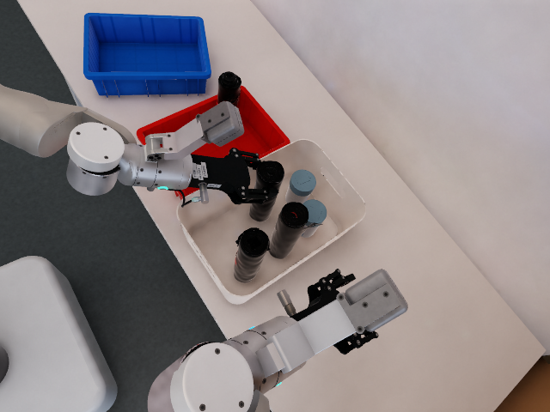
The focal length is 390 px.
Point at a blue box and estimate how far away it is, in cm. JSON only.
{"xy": [177, 51], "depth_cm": 90.7}
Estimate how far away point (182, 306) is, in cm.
137.1
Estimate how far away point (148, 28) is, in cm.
86.6
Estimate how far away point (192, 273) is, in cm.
69.7
